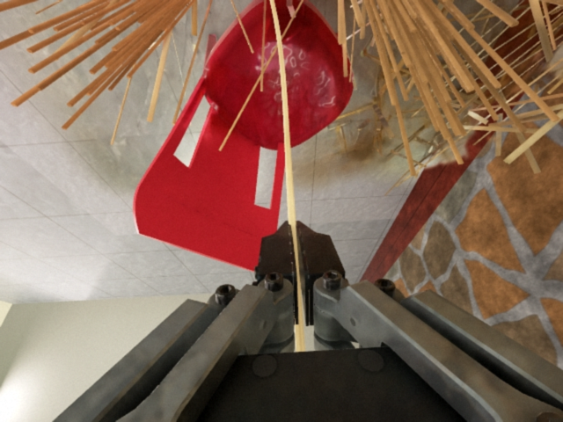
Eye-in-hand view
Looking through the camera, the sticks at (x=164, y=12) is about 19.1 cm away.
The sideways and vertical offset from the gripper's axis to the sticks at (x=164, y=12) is 9.1 cm to the left and 12.7 cm up.
